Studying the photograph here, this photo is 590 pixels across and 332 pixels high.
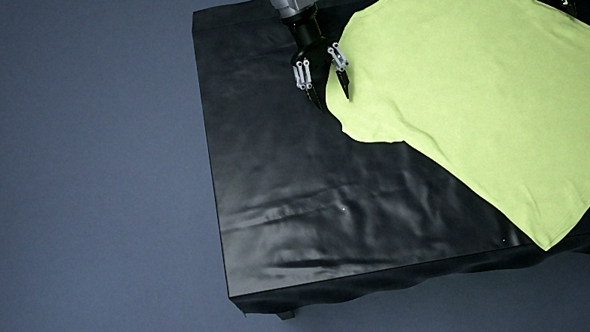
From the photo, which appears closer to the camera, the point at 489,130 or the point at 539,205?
the point at 539,205

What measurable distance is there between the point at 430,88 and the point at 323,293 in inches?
18.19

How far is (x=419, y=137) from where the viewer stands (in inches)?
36.99

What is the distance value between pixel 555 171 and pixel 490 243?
0.19 m

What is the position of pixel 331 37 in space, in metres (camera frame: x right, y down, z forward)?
(0.080, -0.283, 1.060)

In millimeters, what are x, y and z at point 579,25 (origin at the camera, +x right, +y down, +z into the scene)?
(595, -293, 1012)

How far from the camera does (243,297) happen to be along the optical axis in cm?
87.4

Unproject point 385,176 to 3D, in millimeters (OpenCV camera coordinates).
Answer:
(173, 20, 923)

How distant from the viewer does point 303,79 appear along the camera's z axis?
89.1cm

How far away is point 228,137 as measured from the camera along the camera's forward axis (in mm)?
984

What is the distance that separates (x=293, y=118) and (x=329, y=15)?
27.2 cm

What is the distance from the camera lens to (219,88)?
3.385 feet

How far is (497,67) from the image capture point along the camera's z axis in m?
0.99

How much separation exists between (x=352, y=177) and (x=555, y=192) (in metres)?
0.37

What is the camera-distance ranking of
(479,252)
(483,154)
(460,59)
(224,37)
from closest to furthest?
1. (479,252)
2. (483,154)
3. (460,59)
4. (224,37)

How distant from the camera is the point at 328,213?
90.5 centimetres

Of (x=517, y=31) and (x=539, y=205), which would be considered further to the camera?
(x=517, y=31)

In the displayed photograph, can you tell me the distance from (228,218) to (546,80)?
687mm

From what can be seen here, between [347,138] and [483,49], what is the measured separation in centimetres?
34.8

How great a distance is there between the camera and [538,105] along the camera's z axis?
950 millimetres

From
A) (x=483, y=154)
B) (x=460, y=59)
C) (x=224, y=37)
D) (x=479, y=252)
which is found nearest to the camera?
(x=479, y=252)

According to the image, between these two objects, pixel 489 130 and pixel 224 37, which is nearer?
pixel 489 130

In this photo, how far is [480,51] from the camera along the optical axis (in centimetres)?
101.0
